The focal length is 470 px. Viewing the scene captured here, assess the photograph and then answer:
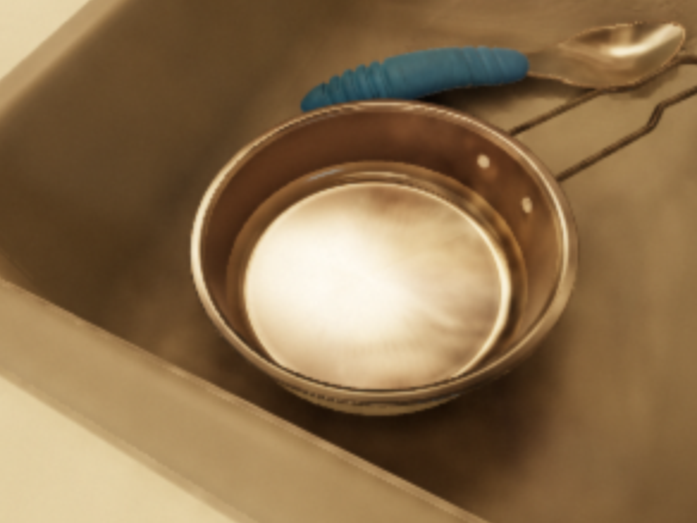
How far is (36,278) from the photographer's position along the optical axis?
0.102 meters

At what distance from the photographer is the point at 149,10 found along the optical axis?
0.411 ft

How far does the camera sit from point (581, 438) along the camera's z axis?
12.4 cm

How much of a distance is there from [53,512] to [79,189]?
8.8 centimetres

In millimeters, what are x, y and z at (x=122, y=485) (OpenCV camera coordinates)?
(-31, 30, 57)

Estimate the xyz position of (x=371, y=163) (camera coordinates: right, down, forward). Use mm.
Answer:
(4, -34, 171)

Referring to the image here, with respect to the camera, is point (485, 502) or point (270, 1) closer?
point (485, 502)

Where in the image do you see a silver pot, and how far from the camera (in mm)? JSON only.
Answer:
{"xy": [366, 309], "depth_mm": 145}

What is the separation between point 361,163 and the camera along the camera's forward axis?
0.562 feet

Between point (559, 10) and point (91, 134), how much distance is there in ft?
0.645

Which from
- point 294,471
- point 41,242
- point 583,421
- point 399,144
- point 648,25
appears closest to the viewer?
point 294,471

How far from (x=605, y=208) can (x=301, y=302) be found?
0.100 m

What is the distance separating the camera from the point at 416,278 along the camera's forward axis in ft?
0.495

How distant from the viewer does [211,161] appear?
0.538ft

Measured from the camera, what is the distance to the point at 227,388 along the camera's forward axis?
13.1cm

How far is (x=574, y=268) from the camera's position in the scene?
4.70 inches

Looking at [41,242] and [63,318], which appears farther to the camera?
[41,242]

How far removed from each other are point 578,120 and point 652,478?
4.99 inches
